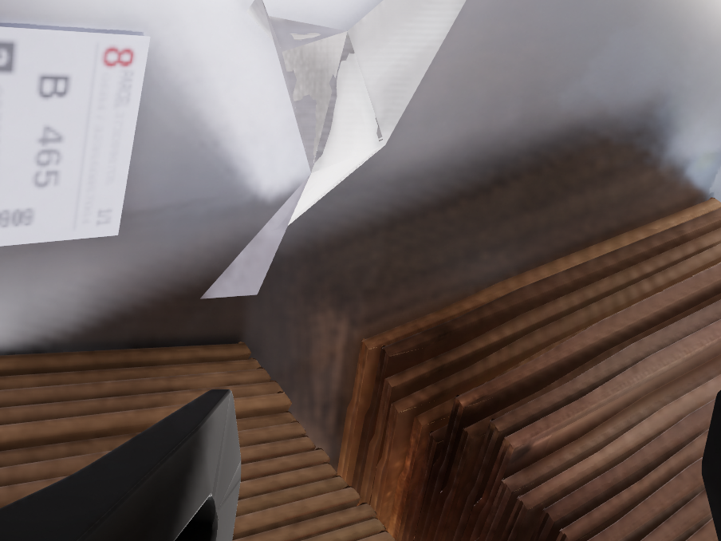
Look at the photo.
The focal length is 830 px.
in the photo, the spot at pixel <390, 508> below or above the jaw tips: below
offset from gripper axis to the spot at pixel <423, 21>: left: 0.3 cm; up: 0.9 cm
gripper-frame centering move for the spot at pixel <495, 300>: right: 4.1 cm; down: 15.8 cm
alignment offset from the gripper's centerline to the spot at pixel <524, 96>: right: 4.6 cm; down: 3.7 cm
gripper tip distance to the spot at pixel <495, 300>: 35.5 cm
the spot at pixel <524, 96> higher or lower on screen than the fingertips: higher
